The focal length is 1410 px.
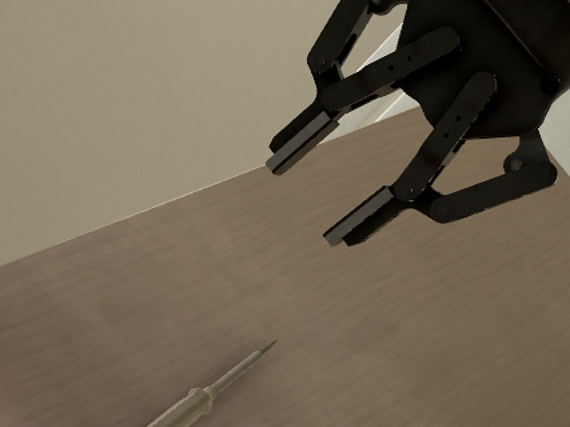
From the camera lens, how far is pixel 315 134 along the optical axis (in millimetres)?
654

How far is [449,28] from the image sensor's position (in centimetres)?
63.3

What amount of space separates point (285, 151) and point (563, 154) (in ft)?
3.11

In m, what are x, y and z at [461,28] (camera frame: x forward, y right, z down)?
(0.640, 0.080, -0.084)

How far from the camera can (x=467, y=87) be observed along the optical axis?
0.63 meters

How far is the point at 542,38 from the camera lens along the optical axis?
0.61m

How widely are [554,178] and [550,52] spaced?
0.06m

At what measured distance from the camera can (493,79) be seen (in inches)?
24.76

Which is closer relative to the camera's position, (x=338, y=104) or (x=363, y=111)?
(x=338, y=104)

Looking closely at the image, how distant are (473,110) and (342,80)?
0.204ft

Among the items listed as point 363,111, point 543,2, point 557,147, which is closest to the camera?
point 543,2

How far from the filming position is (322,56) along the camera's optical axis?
25.61 inches

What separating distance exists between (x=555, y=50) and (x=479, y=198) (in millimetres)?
74

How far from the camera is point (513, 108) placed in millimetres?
636

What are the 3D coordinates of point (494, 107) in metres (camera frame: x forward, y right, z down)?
(0.637, 0.094, -0.048)

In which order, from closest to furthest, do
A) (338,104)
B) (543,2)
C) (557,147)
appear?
(543,2) < (338,104) < (557,147)

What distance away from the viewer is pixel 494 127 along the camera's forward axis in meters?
0.64

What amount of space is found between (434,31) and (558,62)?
0.187 ft

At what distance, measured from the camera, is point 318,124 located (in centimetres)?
65.3

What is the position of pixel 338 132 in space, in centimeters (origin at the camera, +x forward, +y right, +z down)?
(173.2, 6.5, -9.9)

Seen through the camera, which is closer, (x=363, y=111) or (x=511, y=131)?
(x=511, y=131)
